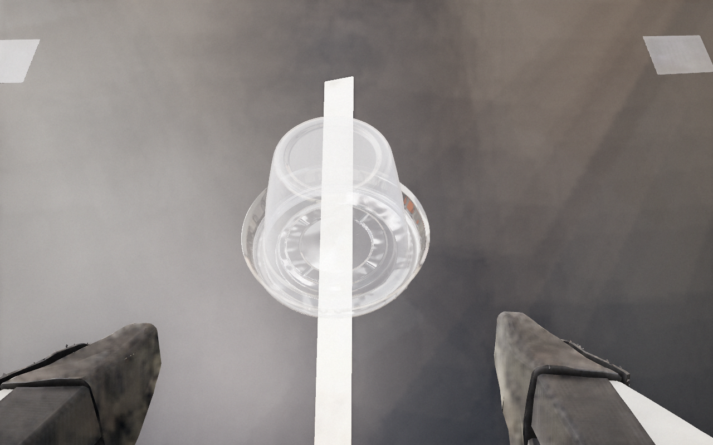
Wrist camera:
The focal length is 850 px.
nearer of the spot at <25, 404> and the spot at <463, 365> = spot at <25, 404>
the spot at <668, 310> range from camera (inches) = 8.3
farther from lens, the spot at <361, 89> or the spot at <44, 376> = spot at <361, 89>
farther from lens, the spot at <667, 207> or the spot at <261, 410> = spot at <667, 207>
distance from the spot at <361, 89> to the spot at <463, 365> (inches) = 4.0
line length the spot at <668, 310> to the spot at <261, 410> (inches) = 4.1
